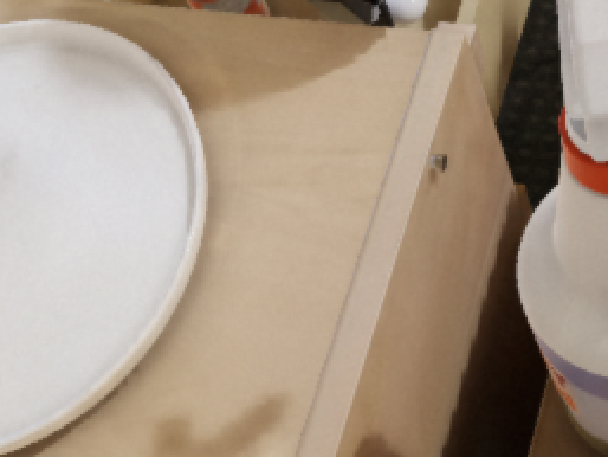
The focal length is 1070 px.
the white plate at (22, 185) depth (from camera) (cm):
61.6
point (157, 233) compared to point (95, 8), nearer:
point (157, 233)
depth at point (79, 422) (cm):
54.6
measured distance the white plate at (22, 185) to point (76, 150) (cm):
3.6
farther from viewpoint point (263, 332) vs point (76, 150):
point (76, 150)
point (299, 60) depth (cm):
60.2
